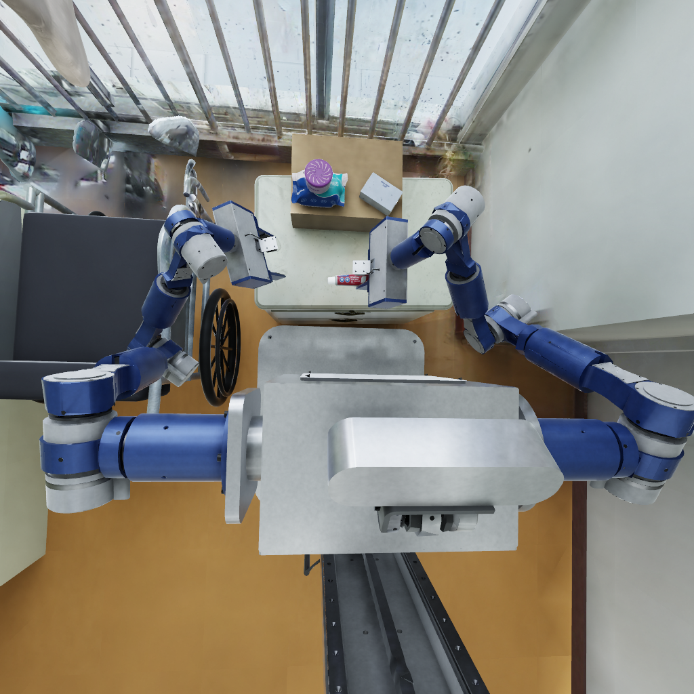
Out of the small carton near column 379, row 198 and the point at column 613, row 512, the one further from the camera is the point at column 613, row 512.
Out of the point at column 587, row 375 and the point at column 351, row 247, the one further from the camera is the point at column 351, row 247.
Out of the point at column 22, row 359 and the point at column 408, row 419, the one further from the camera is the point at column 22, row 359.
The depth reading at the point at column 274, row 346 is 45.7 inches.
